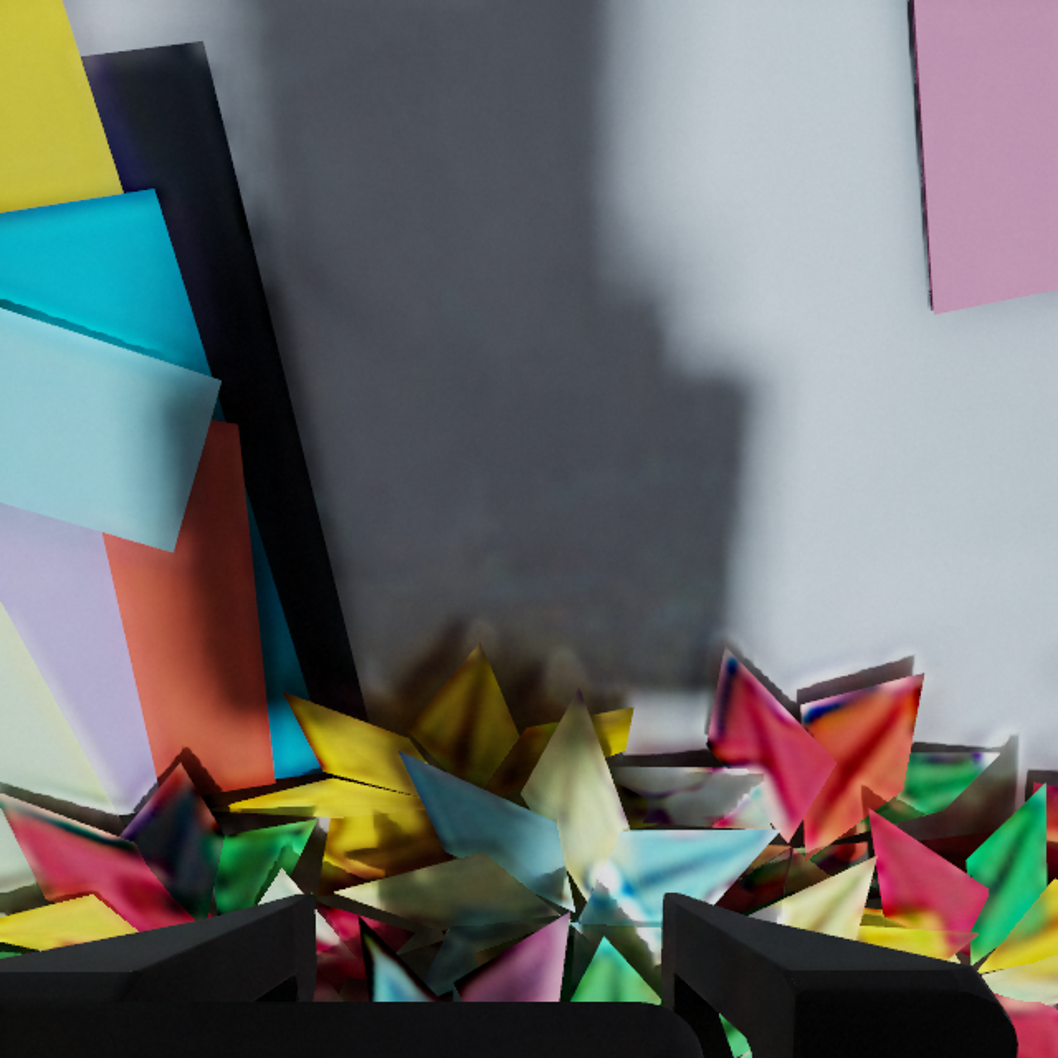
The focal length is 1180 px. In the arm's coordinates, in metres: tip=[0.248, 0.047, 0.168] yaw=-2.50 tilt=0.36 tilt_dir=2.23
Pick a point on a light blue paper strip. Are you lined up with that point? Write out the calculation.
Light blue paper strip: at (106, 428)
Where the gripper would land: (497, 638)
Error right in the image ~ -0.070 m
Error up in the image ~ 0.053 m
Image right, in the arm's axes = (cos(yaw), sin(yaw)) = (cos(-2.50), sin(-2.50)) = (-0.801, -0.598)
Image up, in the arm's axes = (-sin(yaw), cos(yaw)) = (0.598, -0.801)
Move = error right * image right + error up * image up = -0.070 * (-0.801, -0.598) + 0.053 * (0.598, -0.801) = (0.088, -0.001) m
Goal = tip + move = (0.248, 0.047) + (0.088, -0.001) = (0.336, 0.046) m
Length of the move = sqrt(0.088**2 + (-0.001)**2) = 0.088 m
Lined up (within 0.02 m)? 0.088 >= 0.02, so no
